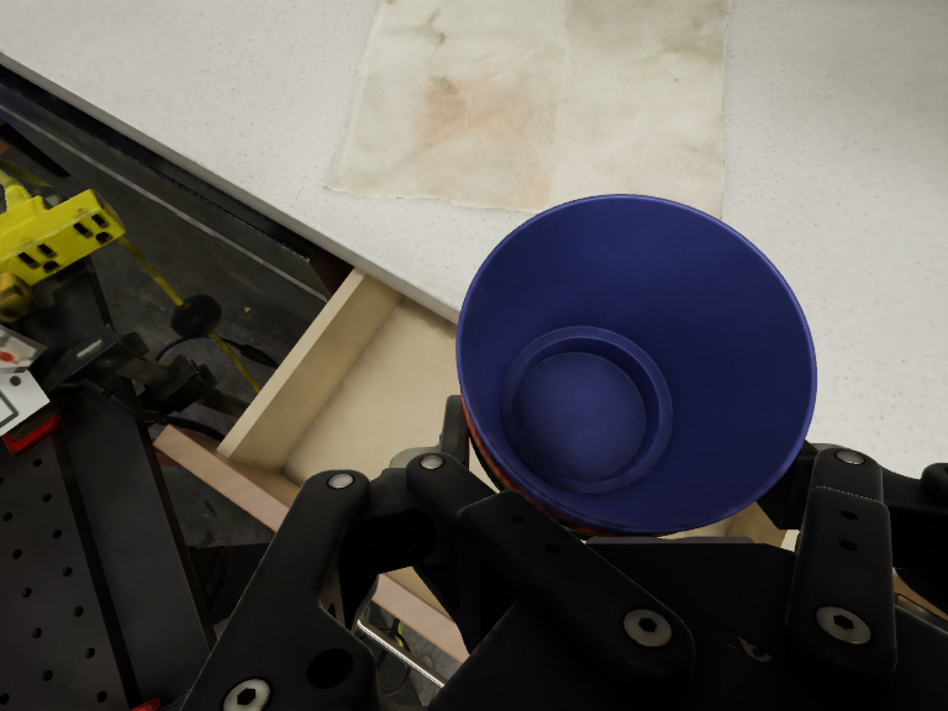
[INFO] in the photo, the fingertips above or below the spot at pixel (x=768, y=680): above
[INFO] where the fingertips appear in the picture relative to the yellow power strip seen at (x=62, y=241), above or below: below
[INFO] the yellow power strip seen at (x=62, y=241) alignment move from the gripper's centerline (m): 0.328 left, 0.021 up
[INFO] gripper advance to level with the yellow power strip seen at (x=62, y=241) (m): 0.224
